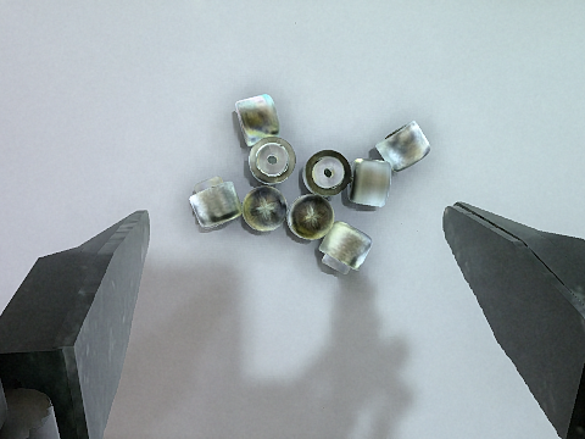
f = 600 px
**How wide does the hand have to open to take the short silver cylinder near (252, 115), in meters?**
0.012 meters

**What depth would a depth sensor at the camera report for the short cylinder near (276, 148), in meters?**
0.187 meters

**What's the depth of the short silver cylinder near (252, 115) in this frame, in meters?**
0.187 meters

